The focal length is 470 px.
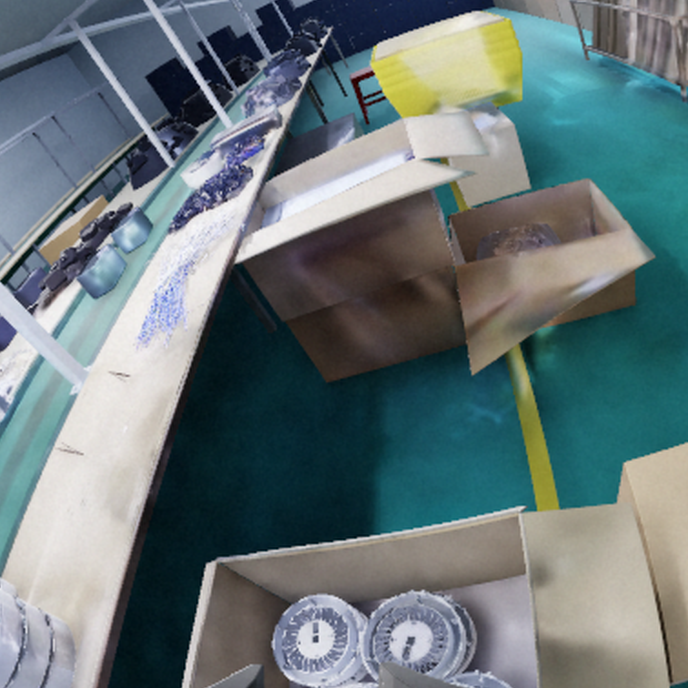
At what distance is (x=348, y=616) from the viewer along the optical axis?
2.247 feet

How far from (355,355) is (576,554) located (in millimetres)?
1140

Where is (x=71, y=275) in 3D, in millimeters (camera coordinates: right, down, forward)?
(-1108, -295, 1682)

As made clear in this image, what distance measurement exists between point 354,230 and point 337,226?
0.044m

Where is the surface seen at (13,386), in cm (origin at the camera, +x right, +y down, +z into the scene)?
(-102.0, 12.2, 119.3)

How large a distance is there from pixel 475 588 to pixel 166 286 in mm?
928

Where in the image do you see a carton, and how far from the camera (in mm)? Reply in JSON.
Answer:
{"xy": [368, 335], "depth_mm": 1493}

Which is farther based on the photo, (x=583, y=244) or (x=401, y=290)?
(x=401, y=290)

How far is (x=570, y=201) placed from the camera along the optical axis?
4.628ft

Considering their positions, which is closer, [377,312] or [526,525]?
[526,525]

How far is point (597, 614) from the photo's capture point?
400mm

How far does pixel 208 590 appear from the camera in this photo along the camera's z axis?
592 mm

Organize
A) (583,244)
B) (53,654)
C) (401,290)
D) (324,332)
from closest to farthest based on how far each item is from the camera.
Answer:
(53,654), (583,244), (401,290), (324,332)

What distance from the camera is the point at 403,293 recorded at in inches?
54.12

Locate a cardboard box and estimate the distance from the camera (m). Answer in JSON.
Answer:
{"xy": [357, 222], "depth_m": 1.192}

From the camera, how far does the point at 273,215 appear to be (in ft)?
4.719

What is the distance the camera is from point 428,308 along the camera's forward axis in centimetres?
140.8

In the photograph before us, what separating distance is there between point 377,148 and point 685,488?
1231mm

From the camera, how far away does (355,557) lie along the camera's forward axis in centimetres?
60.3
